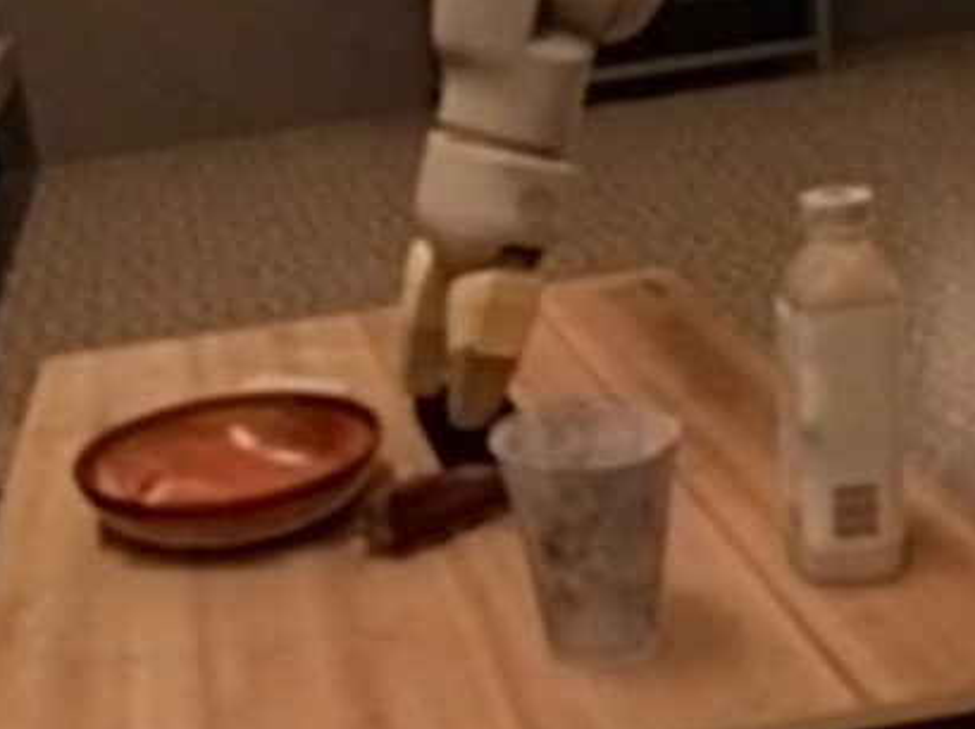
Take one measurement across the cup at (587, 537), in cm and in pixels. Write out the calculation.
Real span ≈ 14.2 cm
Edges: (587, 397), (587, 668)
Span in the image = 668 − 397 = 271 px
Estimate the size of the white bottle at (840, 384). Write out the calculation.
Real span ≈ 19.1 cm
Edges: (840, 234), (840, 586)
Span in the image = 586 − 234 = 352 px
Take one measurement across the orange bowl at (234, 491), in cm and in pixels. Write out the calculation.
Real span ≈ 19.4 cm
Edges: (81, 493), (381, 443)
Span in the image = √((381 − 81)² + (493 − 443)²) = 304 px
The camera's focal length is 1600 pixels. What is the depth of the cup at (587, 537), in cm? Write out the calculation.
Depth = focal length × real span ÷ span in the image = 1600 × 14.2 ÷ 271 = 83.8 cm
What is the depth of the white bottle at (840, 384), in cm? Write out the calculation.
Depth = focal length × real span ÷ span in the image = 1600 × 19.1 ÷ 352 = 86.8 cm
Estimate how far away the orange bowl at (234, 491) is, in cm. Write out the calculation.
Depth = focal length × real span ÷ span in the image = 1600 × 19.4 ÷ 304 = 102.1 cm
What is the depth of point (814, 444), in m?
0.842
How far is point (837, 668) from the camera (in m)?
0.792
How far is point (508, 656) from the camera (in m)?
0.846
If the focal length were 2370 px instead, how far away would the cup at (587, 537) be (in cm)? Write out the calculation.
Depth = focal length × real span ÷ span in the image = 2370 × 14.2 ÷ 271 = 124.2 cm
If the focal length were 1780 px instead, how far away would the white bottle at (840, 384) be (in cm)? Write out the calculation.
Depth = focal length × real span ÷ span in the image = 1780 × 19.1 ÷ 352 = 96.6 cm
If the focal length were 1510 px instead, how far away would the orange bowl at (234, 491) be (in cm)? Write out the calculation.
Depth = focal length × real span ÷ span in the image = 1510 × 19.4 ÷ 304 = 96.4 cm
